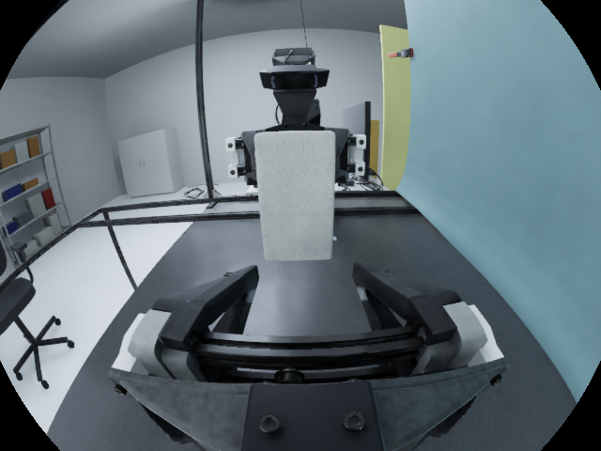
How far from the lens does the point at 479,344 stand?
5.6cm

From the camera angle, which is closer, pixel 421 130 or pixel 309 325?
pixel 309 325

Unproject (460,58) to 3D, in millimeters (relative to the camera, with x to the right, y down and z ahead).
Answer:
(385, -401, 342)

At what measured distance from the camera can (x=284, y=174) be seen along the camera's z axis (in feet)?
0.53

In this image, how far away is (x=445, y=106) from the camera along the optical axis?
46.3 centimetres

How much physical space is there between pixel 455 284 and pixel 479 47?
1.663ft

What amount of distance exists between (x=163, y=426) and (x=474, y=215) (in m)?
0.57

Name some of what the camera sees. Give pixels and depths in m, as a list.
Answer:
- white sponge (294, 228): 0.178 m

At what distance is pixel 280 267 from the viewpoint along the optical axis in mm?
436

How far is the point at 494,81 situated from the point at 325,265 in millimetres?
525

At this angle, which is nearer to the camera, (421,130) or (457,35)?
(457,35)

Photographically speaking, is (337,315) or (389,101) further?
(389,101)

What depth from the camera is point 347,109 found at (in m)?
1.16

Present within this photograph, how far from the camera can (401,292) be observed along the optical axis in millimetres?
85

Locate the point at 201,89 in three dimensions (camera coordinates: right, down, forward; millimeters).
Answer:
(-335, -459, 621)

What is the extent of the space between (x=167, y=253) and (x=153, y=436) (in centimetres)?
42.2

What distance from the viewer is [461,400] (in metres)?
0.04

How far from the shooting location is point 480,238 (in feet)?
1.25
